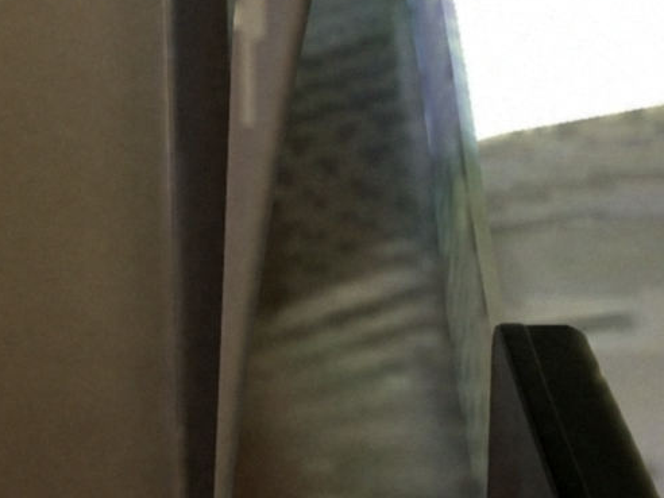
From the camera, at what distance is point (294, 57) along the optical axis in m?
0.084

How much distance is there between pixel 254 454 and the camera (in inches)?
10.82

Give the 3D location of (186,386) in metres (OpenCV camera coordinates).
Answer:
(-0.009, 0.008, 0.099)

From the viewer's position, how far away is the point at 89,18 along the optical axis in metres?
0.083

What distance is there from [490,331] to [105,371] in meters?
0.178

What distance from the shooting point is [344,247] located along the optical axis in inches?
12.12

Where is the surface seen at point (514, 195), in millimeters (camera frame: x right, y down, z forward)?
(35, -10, 324)

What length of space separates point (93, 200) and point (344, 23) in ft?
0.928

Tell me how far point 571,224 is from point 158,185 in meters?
0.233

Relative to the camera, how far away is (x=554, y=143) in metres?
0.343

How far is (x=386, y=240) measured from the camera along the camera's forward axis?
306 mm

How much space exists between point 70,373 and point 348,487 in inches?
7.05

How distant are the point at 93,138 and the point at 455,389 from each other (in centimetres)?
19.2

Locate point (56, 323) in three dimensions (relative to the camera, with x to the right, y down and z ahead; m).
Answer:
(-0.015, 0.004, 0.087)

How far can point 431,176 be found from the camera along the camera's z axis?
12.44 inches

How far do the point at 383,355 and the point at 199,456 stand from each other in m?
0.168

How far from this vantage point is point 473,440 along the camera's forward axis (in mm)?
258

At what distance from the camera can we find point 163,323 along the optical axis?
87mm
